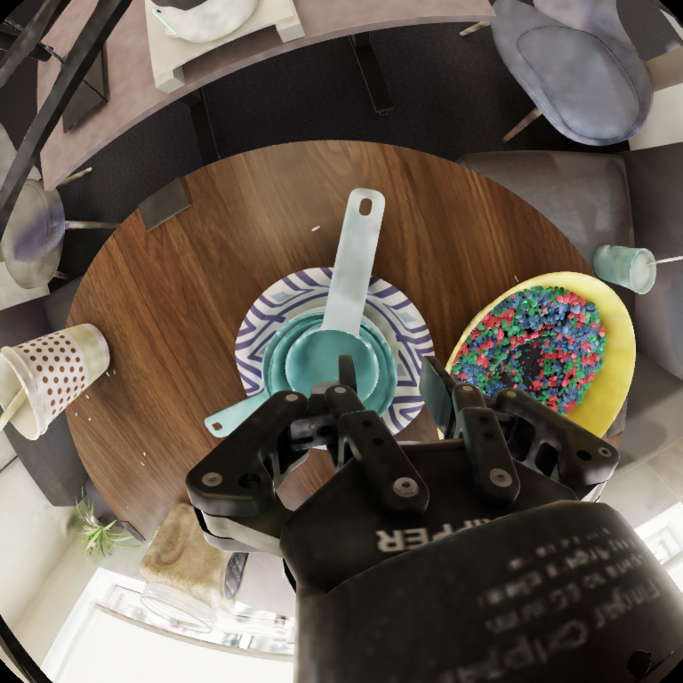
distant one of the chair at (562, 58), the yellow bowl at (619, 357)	The chair.
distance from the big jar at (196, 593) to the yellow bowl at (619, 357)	45.5 cm.
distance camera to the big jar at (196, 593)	23.8 cm.
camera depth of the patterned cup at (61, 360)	21.2 cm.
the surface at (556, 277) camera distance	17.1 cm.
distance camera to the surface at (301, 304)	24.6 cm.
